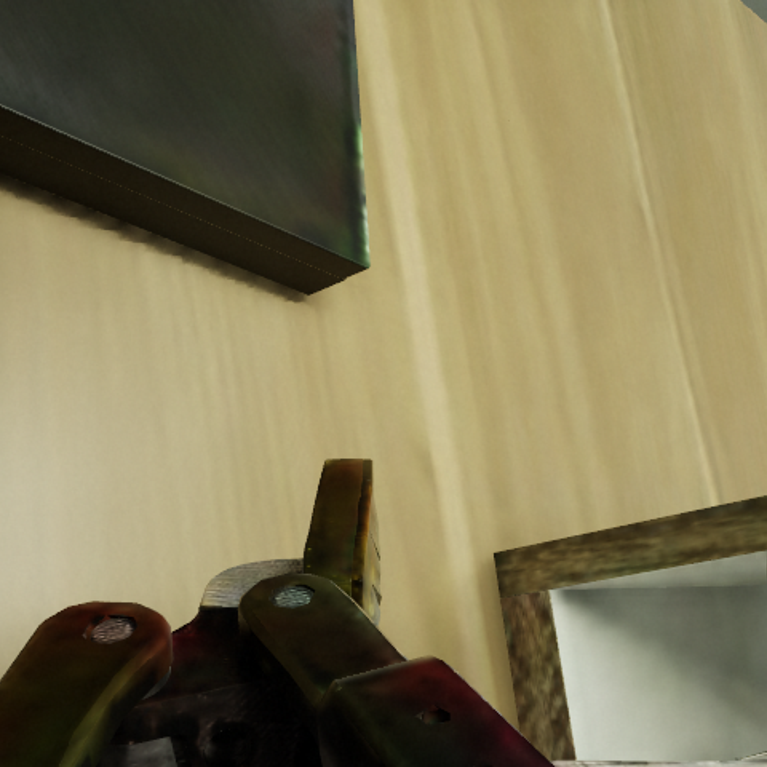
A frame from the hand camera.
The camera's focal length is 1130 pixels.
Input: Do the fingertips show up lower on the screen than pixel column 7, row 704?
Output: no
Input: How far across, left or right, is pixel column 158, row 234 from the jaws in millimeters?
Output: 75 mm left
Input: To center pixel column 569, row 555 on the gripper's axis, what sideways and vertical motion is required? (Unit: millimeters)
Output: 23 mm right and 68 mm down
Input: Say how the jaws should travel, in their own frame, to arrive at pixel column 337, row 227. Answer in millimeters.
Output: 37 mm left, 20 mm up and 103 mm forward
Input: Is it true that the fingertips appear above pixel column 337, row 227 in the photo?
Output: no
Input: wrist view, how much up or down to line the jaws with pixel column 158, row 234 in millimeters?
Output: 22 mm up
